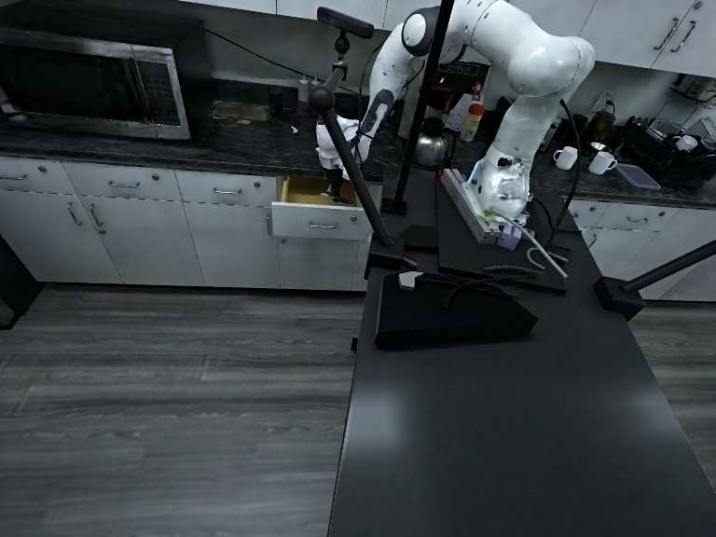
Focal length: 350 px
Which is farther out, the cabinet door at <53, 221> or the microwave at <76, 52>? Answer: Measured from the camera, the farther of the cabinet door at <53, 221> and the microwave at <76, 52> is the cabinet door.
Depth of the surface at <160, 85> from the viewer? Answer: The surface at <160, 85> lies at roughly 1.27 meters from the camera.
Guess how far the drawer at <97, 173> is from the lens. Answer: From the viewpoint of this photo, the drawer at <97, 173> is 1.37 meters away.
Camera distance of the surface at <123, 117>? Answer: The distance between the lens and the surface at <123, 117> is 1.34 meters.
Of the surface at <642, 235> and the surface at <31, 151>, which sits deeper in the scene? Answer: From the camera's viewpoint, the farther of the surface at <642, 235> and the surface at <31, 151> is the surface at <642, 235>.
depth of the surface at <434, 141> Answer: Looking through the camera, the surface at <434, 141> is about 1.48 meters away.
